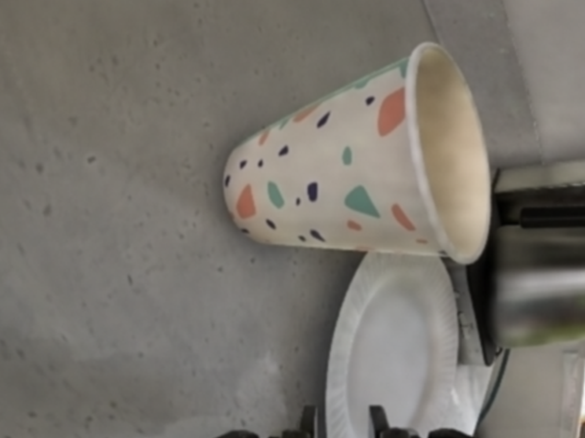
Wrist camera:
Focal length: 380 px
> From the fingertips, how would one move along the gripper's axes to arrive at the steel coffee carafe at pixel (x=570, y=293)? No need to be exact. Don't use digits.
right by nine inches / up by two inches / forward by six inches
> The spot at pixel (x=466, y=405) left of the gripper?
no
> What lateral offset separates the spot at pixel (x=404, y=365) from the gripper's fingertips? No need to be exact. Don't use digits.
right by two inches
